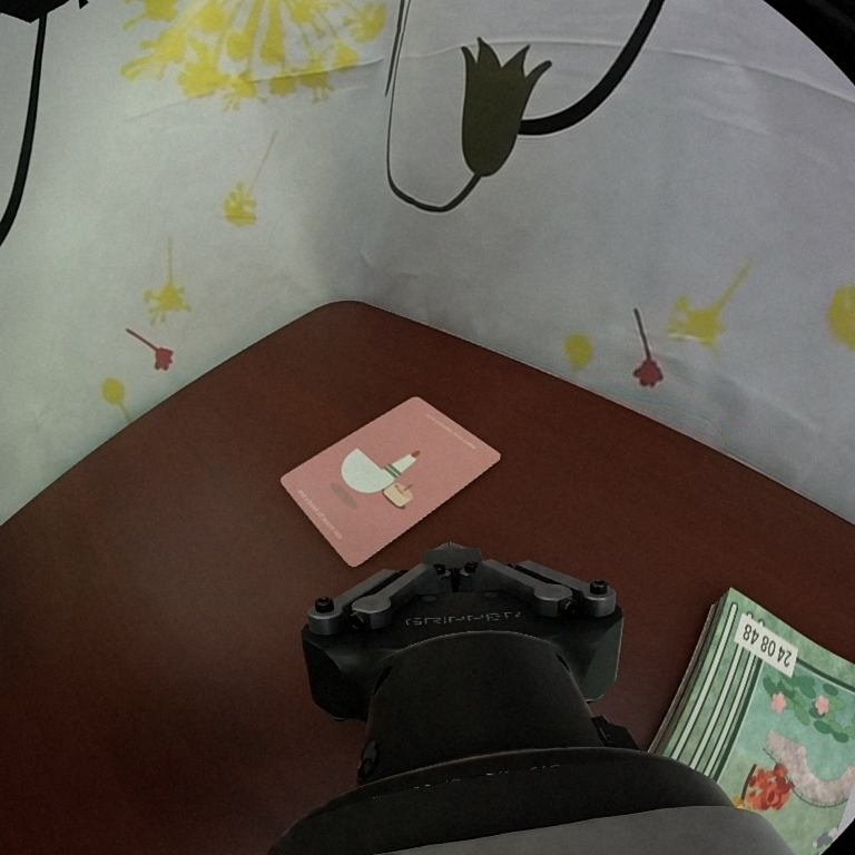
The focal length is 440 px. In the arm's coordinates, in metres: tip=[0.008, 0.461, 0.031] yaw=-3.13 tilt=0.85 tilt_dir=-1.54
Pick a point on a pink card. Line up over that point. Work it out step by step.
Pink card: pixel (376, 505)
Going straight down, the gripper lands at: (448, 572)
Offset right in the image ≈ -0.044 m
Offset up in the image ≈ 0.052 m
Image right, in the arm's axes = (cos(yaw), sin(yaw)) = (cos(-3.13), sin(-3.13)) = (-1.000, -0.012)
Image up, in the arm's axes = (-sin(yaw), cos(yaw)) = (0.012, -1.000)
Move = offset right · image right + offset up · image up = -0.044 · (-1.000, -0.012) + 0.052 · (0.012, -1.000) = (0.045, -0.051) m
Target = tip + move = (0.008, 0.461) + (0.045, -0.051) = (0.053, 0.410) m
Distance to move = √(0.045² + (-0.051)²) = 0.068 m
Lined up to begin with (within 0.02 m)? 0.068 ≥ 0.02, so no
